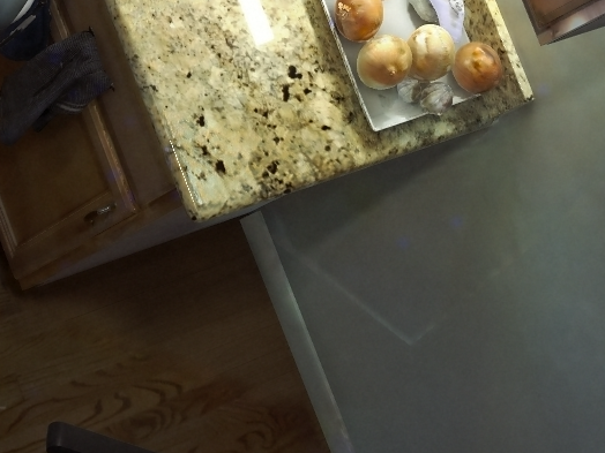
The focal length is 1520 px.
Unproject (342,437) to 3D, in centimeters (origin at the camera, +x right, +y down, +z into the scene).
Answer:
(8.9, 47.2, 340.5)

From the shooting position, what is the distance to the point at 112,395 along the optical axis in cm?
321.2

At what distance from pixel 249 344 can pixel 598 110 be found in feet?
3.808

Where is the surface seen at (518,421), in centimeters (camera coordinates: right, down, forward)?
(41.7, 37.6, 294.0)

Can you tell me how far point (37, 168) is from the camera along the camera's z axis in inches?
110.84

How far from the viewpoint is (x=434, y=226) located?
116.88 inches

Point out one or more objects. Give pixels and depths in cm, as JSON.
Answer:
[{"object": "brown onion", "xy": [479, 63], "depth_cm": 261.4}, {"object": "garlic bulb", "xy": [443, 95], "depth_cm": 257.8}, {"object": "gray cloth", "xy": [43, 76], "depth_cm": 255.8}, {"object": "large onion", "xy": [373, 62], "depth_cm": 251.7}]

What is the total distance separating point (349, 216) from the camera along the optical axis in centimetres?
318.1

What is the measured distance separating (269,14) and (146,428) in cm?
109.2

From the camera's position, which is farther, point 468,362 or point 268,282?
point 268,282

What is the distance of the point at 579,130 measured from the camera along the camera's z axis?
2.588 m

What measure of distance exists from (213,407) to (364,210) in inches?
22.47

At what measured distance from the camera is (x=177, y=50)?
241.7cm

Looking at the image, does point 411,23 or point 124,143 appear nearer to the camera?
point 124,143

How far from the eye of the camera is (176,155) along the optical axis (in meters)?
2.373

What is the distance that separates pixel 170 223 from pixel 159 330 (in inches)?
21.87

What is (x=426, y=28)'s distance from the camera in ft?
8.365

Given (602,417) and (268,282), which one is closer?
(602,417)
